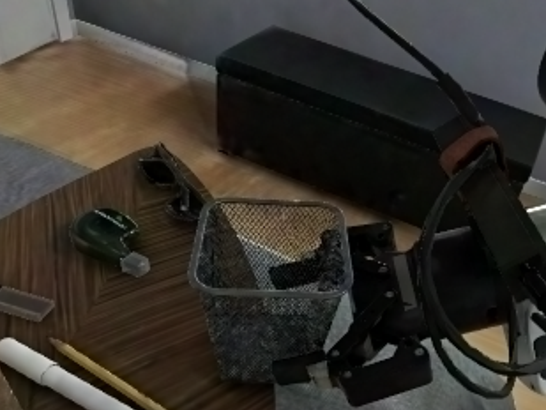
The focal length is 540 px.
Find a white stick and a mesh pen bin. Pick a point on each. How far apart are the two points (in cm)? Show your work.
White stick: at (6, 350), depth ≈ 37.5 cm
Mesh pen bin: at (209, 264), depth ≈ 36.9 cm
Offset in the image plane ≈ 15.5 cm
Depth offset = 37.5 - 36.9 = 0.6 cm
Straight-line distance = sqrt(offset in the image plane^2 + depth offset^2) = sqrt(15.5^2 + 0.6^2) = 15.5 cm
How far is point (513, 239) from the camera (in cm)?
27.1
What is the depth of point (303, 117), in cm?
198.4
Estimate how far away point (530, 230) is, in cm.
26.8
